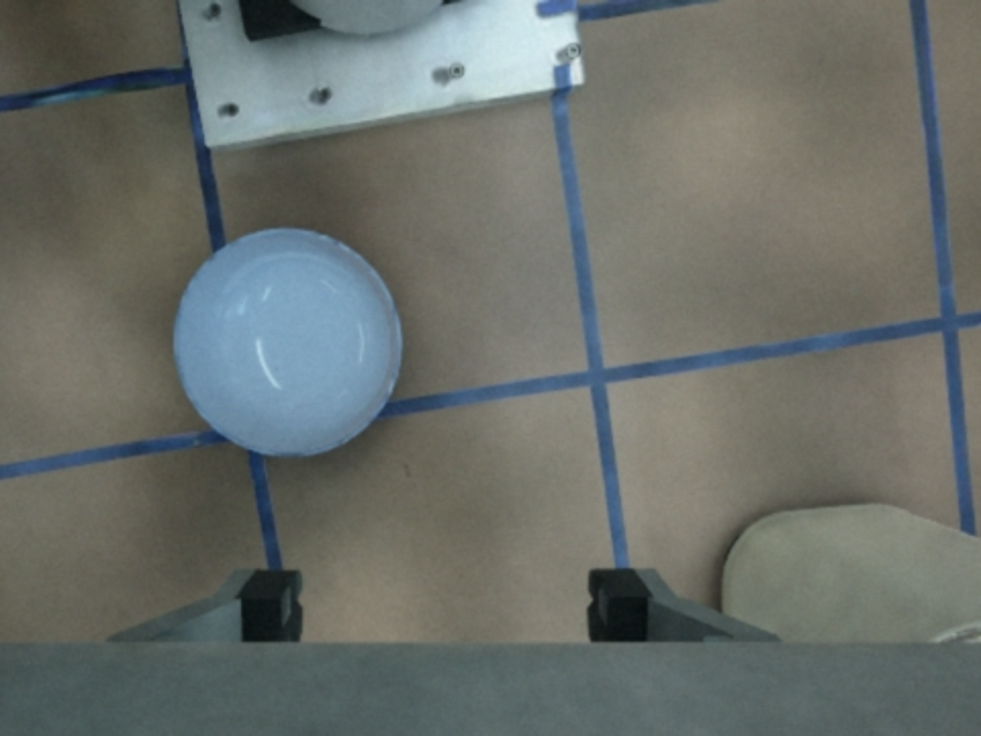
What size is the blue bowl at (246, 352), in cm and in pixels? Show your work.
True size ≈ 13.5 cm
Edges: (174, 342), (402, 342)
Size in the image = 402 - 174 = 228 px
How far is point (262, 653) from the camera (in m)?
0.09
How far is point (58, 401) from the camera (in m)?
0.42
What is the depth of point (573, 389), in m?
0.41
